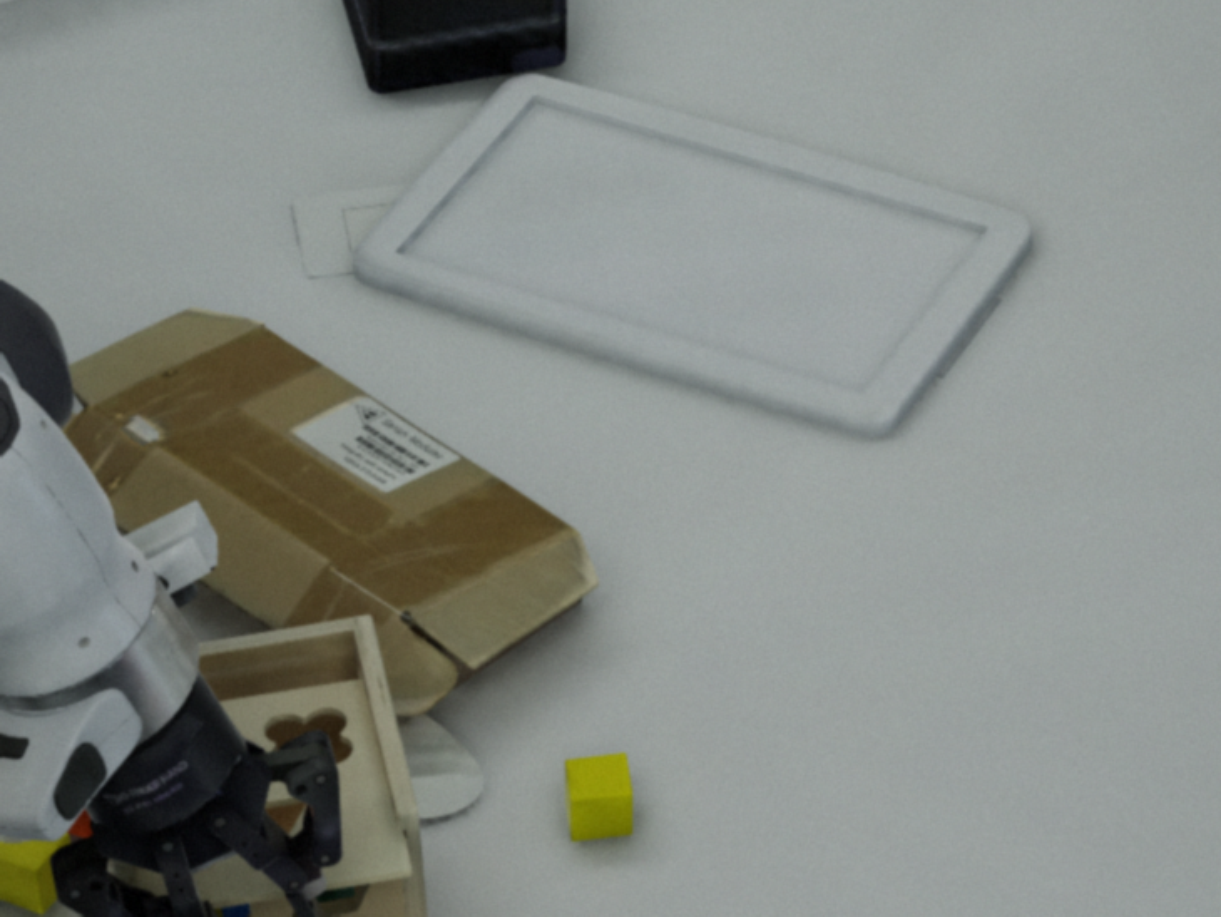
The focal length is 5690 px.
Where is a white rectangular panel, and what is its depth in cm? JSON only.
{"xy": [614, 255], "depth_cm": 313.7}
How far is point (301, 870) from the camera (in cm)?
254.4
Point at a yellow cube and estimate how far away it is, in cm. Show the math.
Position in the image: (604, 812)
Edge pixels: (594, 756), (603, 838)
Size in pixels = √((603 - 594)² + (838 - 756)²) = 82 px
Real size ≈ 4.0 cm
Depth = focal length · real size / size in pixels = 5690 · 4.0 / 82 = 277.6 cm
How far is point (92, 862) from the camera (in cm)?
251.8
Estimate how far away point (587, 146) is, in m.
3.215
